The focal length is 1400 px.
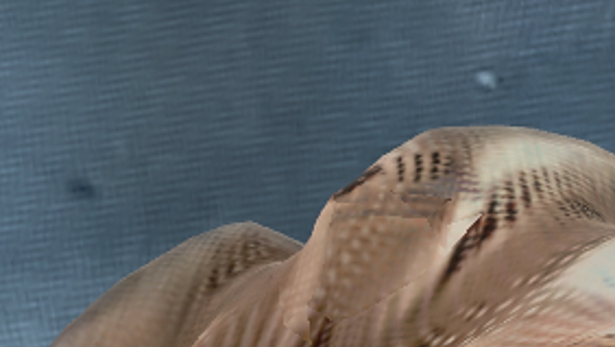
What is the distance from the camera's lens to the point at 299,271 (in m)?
0.103

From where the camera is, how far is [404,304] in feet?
0.314

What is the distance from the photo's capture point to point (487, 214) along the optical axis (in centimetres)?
9.7

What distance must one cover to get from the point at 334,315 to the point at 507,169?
0.052ft

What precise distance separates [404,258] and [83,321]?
0.097 feet

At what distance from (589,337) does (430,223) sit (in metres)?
0.028

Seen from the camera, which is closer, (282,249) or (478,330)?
(478,330)

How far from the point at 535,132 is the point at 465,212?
0.040 ft

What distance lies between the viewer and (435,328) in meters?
0.092

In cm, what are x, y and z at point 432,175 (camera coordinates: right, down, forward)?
(0.9, 0.0, 10.1)

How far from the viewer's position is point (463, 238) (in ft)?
0.316

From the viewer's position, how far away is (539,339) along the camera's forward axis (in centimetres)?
7.6

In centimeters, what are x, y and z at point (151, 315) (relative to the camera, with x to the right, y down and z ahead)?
(-1.3, 1.1, 11.3)

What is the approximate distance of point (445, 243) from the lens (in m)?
0.097

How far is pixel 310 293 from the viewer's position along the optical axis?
100 mm

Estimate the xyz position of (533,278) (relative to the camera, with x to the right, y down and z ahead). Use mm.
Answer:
(14, 6, 88)

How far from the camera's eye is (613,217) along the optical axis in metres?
0.100

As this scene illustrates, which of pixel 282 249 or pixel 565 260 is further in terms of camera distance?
pixel 282 249
